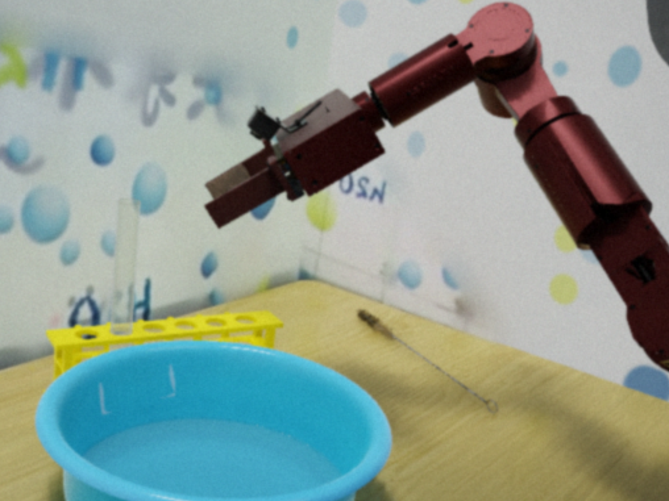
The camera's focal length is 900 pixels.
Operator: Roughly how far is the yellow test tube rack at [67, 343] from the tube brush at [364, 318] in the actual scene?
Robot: about 0.457 meters
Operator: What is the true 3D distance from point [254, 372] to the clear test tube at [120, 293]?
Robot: about 0.139 meters
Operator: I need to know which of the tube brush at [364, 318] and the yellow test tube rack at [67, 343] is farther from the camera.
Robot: the tube brush
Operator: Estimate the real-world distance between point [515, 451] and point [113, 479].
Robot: about 0.434 meters
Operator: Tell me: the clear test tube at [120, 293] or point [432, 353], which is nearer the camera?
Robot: the clear test tube at [120, 293]
